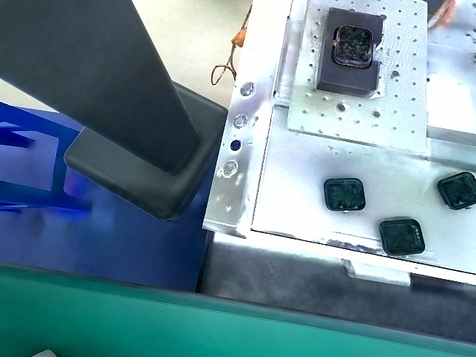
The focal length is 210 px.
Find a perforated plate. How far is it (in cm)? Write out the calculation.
Position in the image: (398, 76)
Edges: (297, 57), (426, 78)
Size in the image = sqrt((426 - 297)^2 + (78 - 57)^2) = 131 px
Real size: about 14.8 cm
Distance = focal length * real size / size in the image = 210 * 14.8 / 131 = 23.7 cm
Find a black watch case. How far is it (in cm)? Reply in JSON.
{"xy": [453, 189], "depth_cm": 24.9}
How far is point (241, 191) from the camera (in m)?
0.26
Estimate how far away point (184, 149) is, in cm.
64.1
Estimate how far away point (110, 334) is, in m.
0.18
